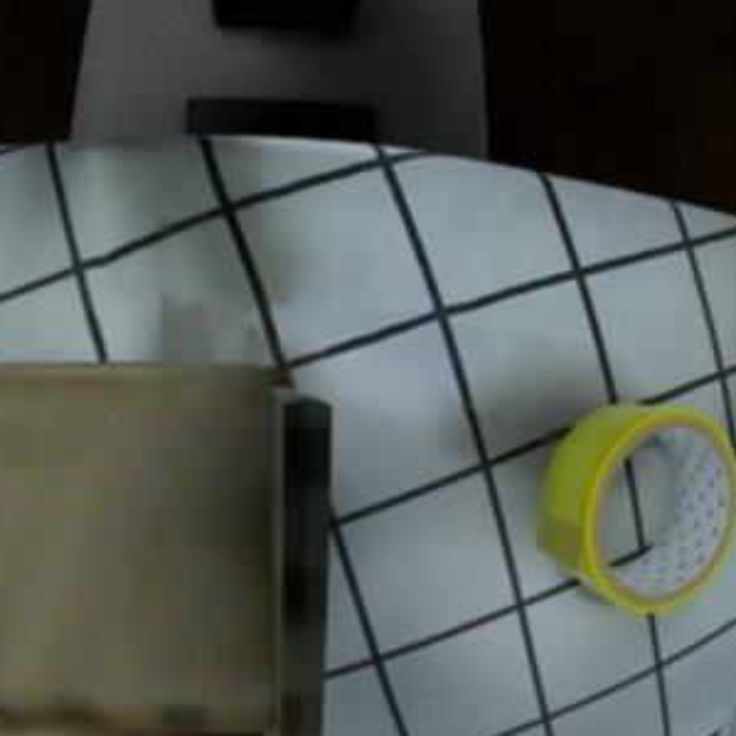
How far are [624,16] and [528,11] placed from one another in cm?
19.7

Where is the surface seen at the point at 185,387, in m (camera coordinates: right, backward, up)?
(-0.023, -0.075, -0.002)

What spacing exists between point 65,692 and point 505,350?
0.886 ft

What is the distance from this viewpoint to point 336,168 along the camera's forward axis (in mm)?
277

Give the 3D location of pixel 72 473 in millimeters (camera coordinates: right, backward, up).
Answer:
(-30, -57, -11)

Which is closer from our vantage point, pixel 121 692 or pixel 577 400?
pixel 121 692

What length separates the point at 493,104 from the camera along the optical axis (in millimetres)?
864

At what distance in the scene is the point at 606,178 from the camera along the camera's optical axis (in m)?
0.894

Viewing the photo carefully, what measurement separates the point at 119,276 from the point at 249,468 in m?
0.227

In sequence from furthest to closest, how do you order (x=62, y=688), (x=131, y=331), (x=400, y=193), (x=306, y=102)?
(x=306, y=102) → (x=400, y=193) → (x=131, y=331) → (x=62, y=688)

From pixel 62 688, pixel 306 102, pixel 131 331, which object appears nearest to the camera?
pixel 62 688

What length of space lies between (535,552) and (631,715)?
13.3 centimetres

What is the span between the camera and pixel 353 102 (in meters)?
0.627

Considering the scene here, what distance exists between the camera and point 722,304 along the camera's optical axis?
0.313 metres

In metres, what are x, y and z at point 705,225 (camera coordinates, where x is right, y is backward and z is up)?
(0.193, -0.312, 0.081)

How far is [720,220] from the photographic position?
31.4 centimetres

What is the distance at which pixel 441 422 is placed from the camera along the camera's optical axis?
283mm

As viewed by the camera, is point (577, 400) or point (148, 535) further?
point (577, 400)

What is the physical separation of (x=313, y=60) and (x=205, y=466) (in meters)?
0.660

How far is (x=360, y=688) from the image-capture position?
0.275m

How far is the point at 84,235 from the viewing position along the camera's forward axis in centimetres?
25.6

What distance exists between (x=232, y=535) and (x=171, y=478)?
10 millimetres

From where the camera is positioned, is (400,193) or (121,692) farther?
(400,193)
